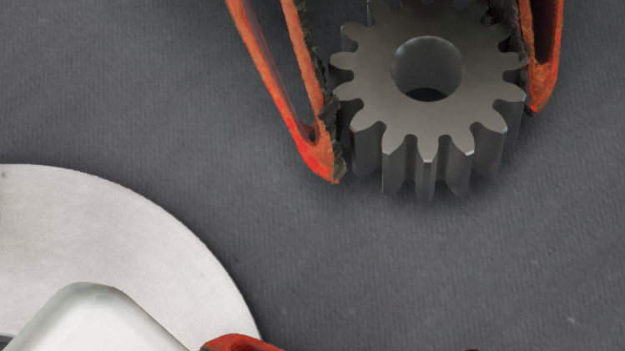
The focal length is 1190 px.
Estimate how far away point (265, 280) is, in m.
0.29
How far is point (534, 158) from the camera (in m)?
0.29
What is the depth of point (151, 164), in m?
0.30
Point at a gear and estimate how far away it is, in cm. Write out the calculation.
Location: (395, 129)
Edges: (428, 4), (428, 203)
Apparent size = 203 - 4 = 199 px
Physical size ≈ 4.3 cm
Distance from the camera = focal length * physical size / apparent size = 1190 * 4.3 / 199 = 25.7 cm
